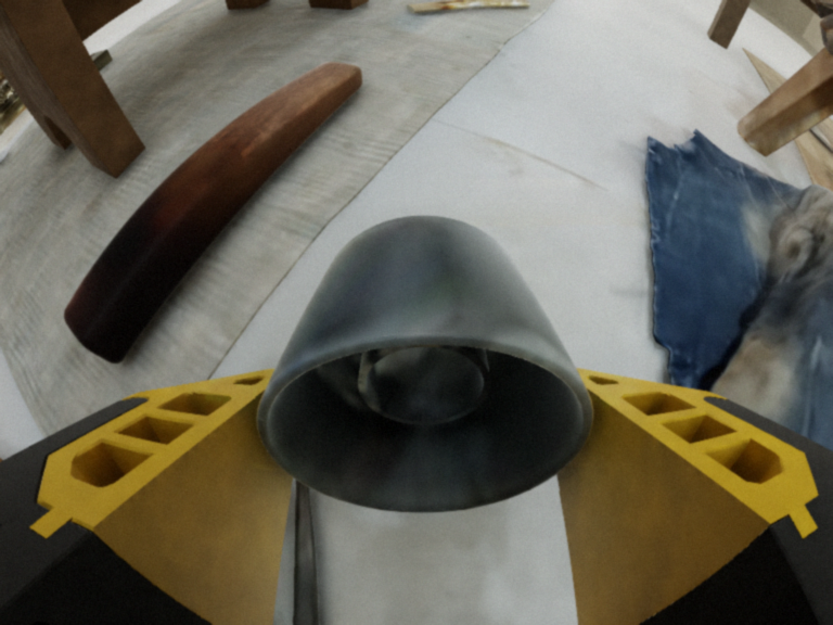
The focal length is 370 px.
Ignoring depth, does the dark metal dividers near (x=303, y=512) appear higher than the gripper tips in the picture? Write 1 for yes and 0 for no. 0
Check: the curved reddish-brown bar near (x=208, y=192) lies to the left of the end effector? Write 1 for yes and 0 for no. 1
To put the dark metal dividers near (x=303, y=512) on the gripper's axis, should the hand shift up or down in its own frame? down
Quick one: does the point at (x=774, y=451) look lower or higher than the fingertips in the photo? lower
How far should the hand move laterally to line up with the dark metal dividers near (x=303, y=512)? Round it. left by 0.05 meters
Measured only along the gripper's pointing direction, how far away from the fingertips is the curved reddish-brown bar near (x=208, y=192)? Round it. 0.10 meters
